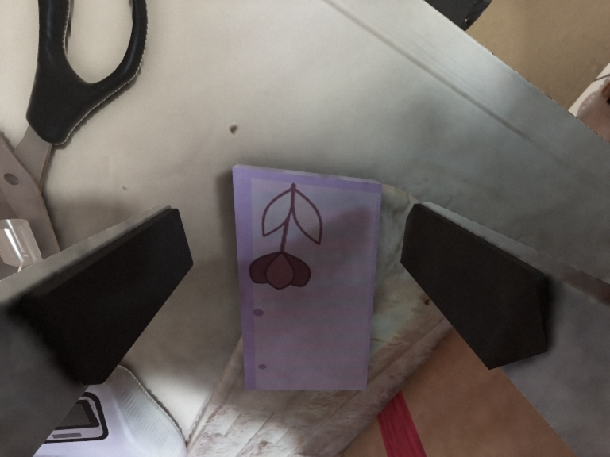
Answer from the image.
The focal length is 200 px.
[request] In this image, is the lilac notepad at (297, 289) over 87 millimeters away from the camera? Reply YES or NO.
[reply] YES
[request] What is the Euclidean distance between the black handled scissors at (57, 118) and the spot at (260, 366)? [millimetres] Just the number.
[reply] 162
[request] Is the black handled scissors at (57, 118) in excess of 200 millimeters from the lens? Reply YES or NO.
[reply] NO
